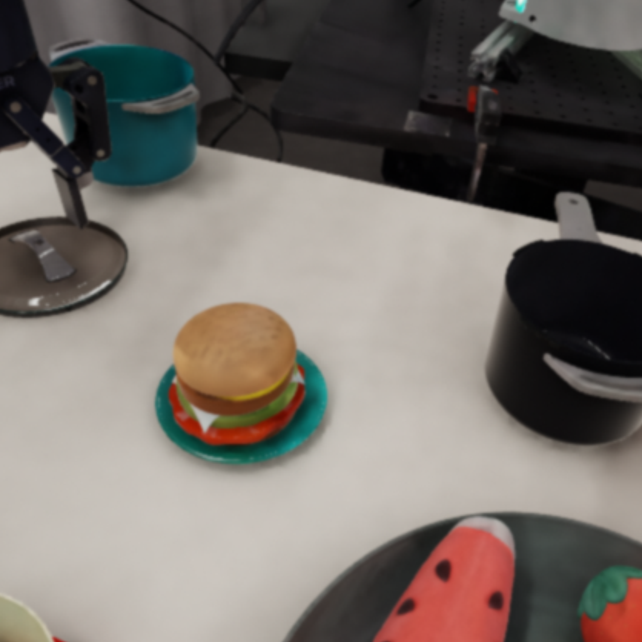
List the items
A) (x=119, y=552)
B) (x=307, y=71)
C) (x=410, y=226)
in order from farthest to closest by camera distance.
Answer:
1. (x=307, y=71)
2. (x=410, y=226)
3. (x=119, y=552)

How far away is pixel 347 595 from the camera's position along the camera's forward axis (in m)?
0.290

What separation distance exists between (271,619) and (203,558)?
4.7 centimetres

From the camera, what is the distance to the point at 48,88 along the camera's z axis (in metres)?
0.416

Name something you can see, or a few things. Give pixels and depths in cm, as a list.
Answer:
- toy hamburger (251,387): 34.6 cm
- black pot (561,335): 46.0 cm
- red strawberry (619,630): 26.2 cm

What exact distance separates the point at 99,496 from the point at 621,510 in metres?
0.286

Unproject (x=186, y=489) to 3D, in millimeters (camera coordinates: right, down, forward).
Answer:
(-72, 91, 361)

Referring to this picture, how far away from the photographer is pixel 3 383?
16.28 inches

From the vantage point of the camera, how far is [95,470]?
36.8 cm

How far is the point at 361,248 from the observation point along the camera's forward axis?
0.534 meters

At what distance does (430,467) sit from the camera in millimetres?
375

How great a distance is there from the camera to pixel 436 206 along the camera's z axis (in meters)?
0.587

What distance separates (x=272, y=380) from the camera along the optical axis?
0.351 metres

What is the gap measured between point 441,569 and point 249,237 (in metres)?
0.333

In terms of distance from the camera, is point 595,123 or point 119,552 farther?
point 595,123

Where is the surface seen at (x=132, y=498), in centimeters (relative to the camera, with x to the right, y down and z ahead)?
(-9.9, 9.4, 35.6)

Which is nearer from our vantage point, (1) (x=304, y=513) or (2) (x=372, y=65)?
(1) (x=304, y=513)

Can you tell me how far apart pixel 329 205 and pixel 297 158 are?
170.5cm
